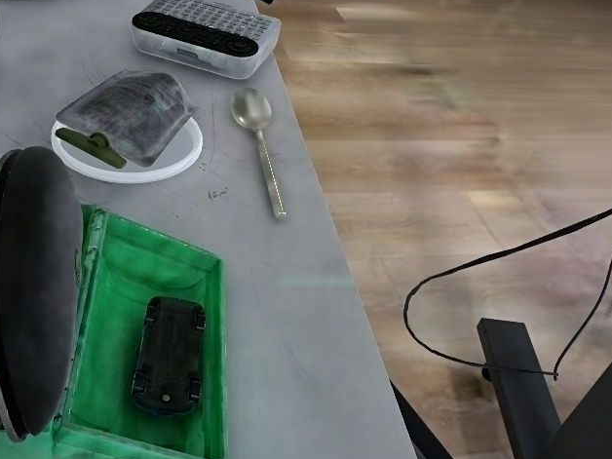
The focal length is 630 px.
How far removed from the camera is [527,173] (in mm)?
1762

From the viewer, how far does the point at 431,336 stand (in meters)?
1.24

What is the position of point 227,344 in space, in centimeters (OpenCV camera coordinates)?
(-4.5, 6.6, 36.1)

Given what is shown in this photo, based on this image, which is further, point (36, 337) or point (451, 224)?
point (451, 224)

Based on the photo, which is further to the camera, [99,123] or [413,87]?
[413,87]

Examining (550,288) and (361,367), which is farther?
(550,288)

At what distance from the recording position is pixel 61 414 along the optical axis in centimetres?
24.2

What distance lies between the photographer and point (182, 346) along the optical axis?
0.32m

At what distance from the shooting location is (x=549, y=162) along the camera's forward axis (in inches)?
71.99

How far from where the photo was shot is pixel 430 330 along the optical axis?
125.3 cm

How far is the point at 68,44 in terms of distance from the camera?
0.60 m

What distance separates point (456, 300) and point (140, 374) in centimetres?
110.4

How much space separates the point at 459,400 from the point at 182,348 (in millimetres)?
915

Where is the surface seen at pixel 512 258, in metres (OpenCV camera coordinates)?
(0.457, 0.066, 1.471)

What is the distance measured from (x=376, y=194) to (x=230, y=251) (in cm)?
117.3

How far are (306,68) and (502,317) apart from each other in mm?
1061

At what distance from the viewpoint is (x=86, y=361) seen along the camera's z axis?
0.979ft
